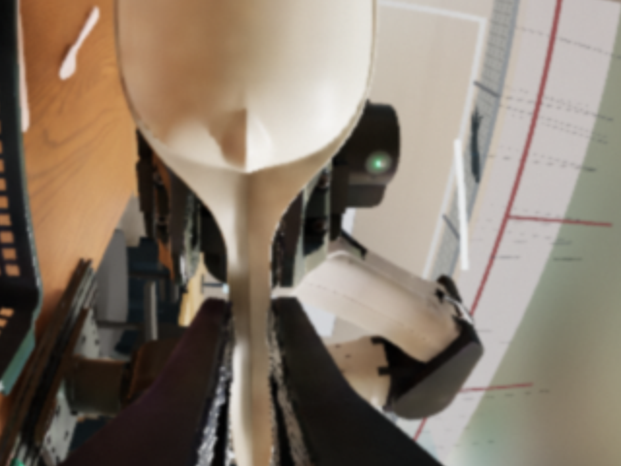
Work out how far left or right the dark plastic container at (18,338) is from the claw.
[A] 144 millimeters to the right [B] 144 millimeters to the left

[B] 144 millimeters to the left

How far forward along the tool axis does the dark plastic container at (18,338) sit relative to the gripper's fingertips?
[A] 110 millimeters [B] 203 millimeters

[A] 110 millimeters

